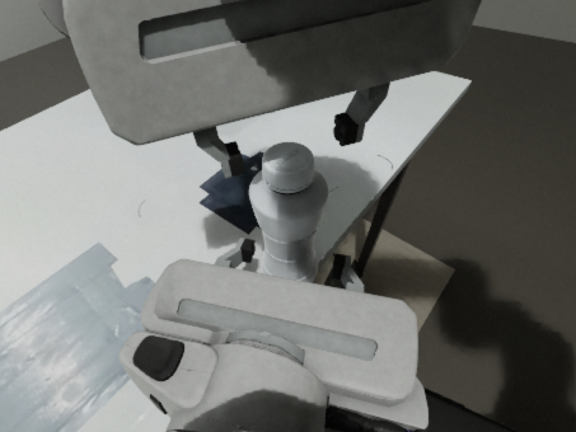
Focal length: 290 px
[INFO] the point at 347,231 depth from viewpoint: 41.3cm
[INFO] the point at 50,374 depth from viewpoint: 28.5cm
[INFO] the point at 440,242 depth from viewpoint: 130.6cm
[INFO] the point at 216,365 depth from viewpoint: 16.0cm
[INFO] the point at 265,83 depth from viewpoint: 15.0cm
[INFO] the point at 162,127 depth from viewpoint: 14.6cm
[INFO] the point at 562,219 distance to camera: 138.1cm
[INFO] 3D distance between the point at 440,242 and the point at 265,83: 134.2cm
